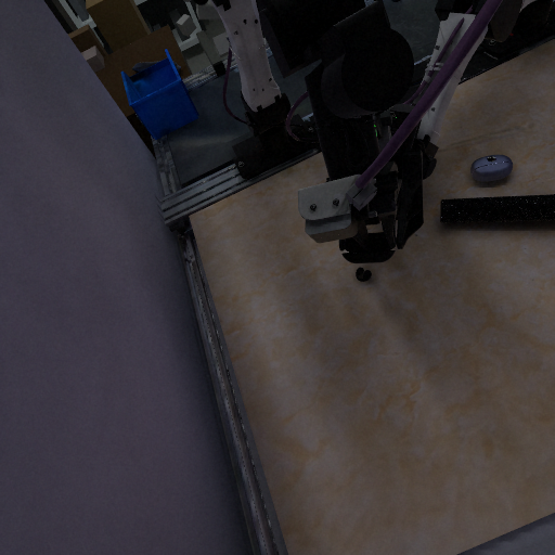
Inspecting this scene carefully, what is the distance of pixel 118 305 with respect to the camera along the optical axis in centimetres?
44.4

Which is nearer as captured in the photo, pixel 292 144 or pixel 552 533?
pixel 552 533

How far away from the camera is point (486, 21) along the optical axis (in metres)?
0.173

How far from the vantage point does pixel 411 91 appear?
811 mm

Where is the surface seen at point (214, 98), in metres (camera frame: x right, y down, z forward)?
(-0.187, -0.528, 1.042)

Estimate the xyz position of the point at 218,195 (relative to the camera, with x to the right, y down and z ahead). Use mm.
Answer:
(-136, -188, 812)

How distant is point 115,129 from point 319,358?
0.649 m

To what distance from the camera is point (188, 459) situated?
17.29 inches

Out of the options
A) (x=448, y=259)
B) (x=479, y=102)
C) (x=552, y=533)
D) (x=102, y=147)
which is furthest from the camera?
(x=479, y=102)

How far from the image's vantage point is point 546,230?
1.822 feet

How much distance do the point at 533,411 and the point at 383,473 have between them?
0.665 ft

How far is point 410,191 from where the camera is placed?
45.6 centimetres

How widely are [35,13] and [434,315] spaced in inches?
33.15

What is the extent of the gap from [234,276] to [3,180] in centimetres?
39.7

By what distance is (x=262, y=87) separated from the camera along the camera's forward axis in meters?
0.628

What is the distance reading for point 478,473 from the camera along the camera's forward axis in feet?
1.396

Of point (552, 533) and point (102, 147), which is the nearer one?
point (552, 533)
